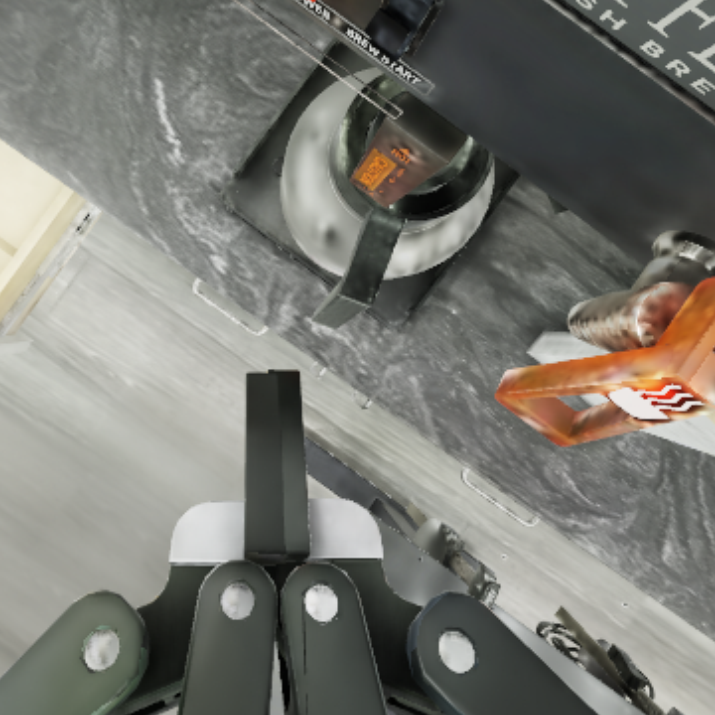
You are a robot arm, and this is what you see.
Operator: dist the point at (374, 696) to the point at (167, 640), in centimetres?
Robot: 3.0 centimetres
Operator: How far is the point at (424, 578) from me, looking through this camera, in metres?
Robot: 0.675 metres
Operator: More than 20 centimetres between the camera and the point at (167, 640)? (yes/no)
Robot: No
